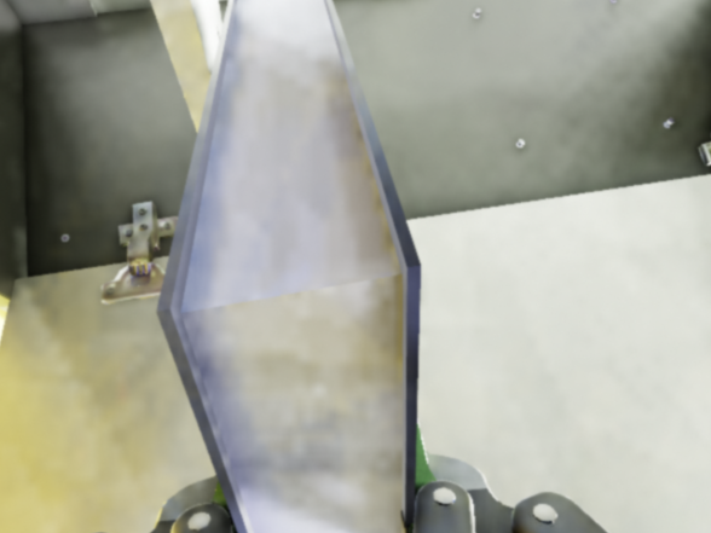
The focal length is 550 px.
### How far does the book at (287, 341) lie from the point of view of this shot, in cm? Digits only.
8.2

### Pick the nearer of the surface at (550, 323) and the surface at (46, 202).
surface at (550, 323)

### Let me know the depth of the surface at (683, 239). Use cm. Digits only.
47.1

### Next: depth of the surface at (123, 271) minus depth of the surface at (670, 459). Use cm. Digits only.
9.2

### Check whether the distance from the camera to the surface at (282, 0) exceeds 10 centimeters. Write 1 for yes and 0 for no.
1

### Say the depth of the surface at (241, 323). Use cm. Digits only.
7.9

